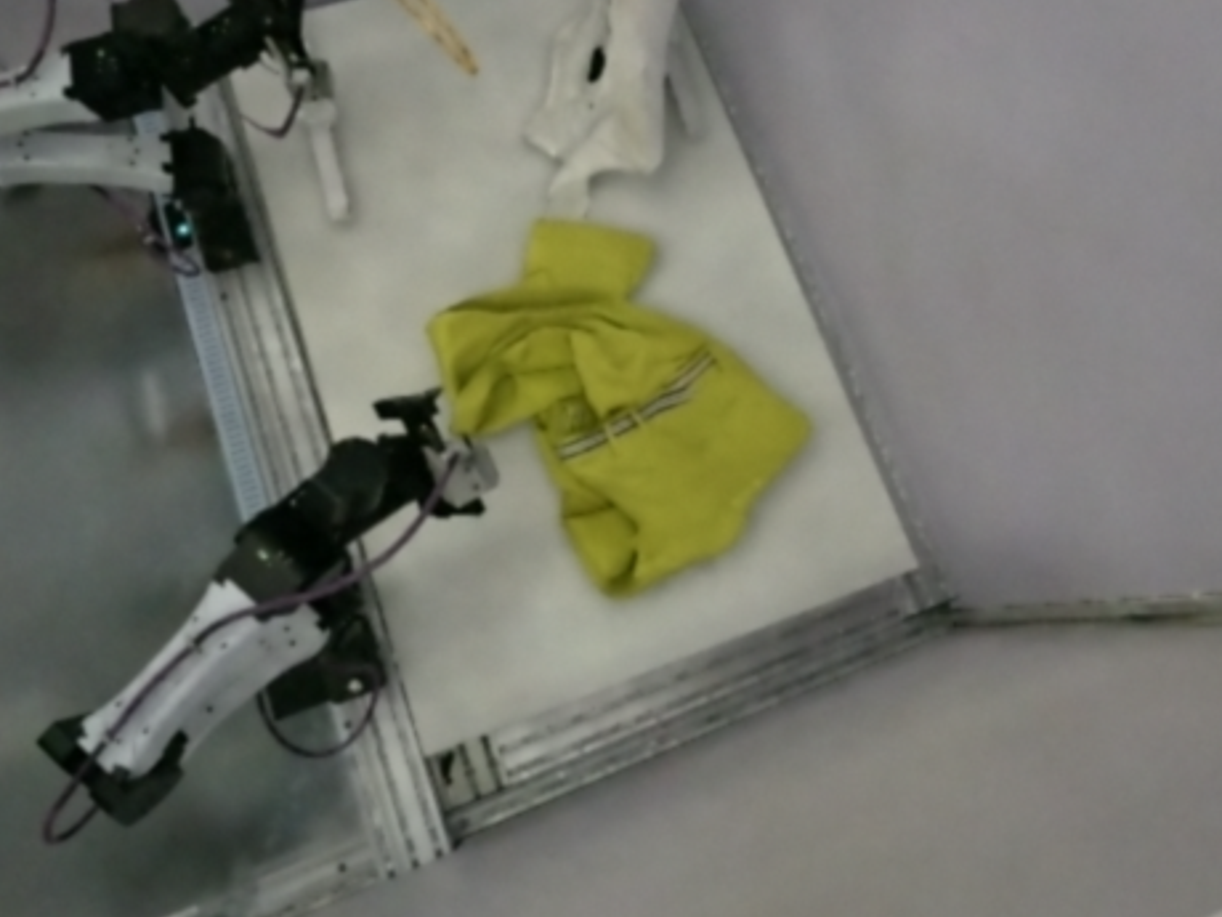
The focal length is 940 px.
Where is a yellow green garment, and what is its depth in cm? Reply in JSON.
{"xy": [676, 498], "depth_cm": 122.1}
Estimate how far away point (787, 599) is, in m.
1.273
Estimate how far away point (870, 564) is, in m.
1.294
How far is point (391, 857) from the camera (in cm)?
115.1
